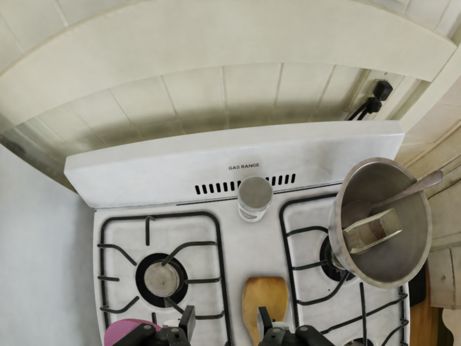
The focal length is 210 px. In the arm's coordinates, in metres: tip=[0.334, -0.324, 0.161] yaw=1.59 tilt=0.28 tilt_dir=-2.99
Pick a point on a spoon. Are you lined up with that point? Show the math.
Spoon: pixel (362, 212)
Where the gripper would land: (231, 290)
Gap right in the image ≈ 0.208 m
Gap up in the image ≈ 0.106 m
Image right, in the arm's axes = (cos(yaw), sin(yaw)) = (cos(1.59), sin(1.59)) = (-0.019, 1.000)
Image up, in the arm's axes = (-sin(yaw), cos(yaw)) = (-1.000, -0.019)
Move = gap right · image right + gap up · image up = 0.208 · (-0.019, 1.000) + 0.106 · (-1.000, -0.019) = (-0.110, 0.206) m
Target = tip + move = (0.334, -0.324) + (-0.110, 0.206) = (0.224, -0.118) m
Distance to move = √((-0.110)² + 0.206²) = 0.234 m
Lined up (within 0.02 m)? 0.234 ≥ 0.02, so no
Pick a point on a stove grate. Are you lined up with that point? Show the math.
Stove grate: pixel (310, 228)
Where the gripper would land: (231, 290)
Gap right in the image ≈ 0.123 m
Gap up in the image ≈ 0.094 m
Image right, in the arm's axes = (cos(yaw), sin(yaw)) = (cos(1.59), sin(1.59)) = (-0.019, 1.000)
Image up, in the arm's axes = (-sin(yaw), cos(yaw)) = (-1.000, -0.019)
Move = gap right · image right + gap up · image up = 0.123 · (-0.019, 1.000) + 0.094 · (-1.000, -0.019) = (-0.096, 0.121) m
Target = tip + move = (0.334, -0.324) + (-0.096, 0.121) = (0.238, -0.203) m
Distance to move = √((-0.096)² + 0.121²) = 0.154 m
Lined up (within 0.02 m)? 0.154 ≥ 0.02, so no
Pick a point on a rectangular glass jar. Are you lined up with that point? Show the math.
Rectangular glass jar: pixel (389, 223)
Where the gripper would land: (231, 290)
Gap right in the image ≈ 0.240 m
Gap up in the image ≈ 0.079 m
Image right, in the arm's axes = (cos(yaw), sin(yaw)) = (cos(1.59), sin(1.59)) = (-0.019, 1.000)
Image up, in the arm's axes = (-sin(yaw), cos(yaw)) = (-1.000, -0.019)
Move = gap right · image right + gap up · image up = 0.240 · (-0.019, 1.000) + 0.079 · (-1.000, -0.019) = (-0.084, 0.238) m
Target = tip + move = (0.334, -0.324) + (-0.084, 0.238) = (0.250, -0.086) m
Distance to move = √((-0.084)² + 0.238²) = 0.252 m
Lined up (within 0.02 m)? 0.252 ≥ 0.02, so no
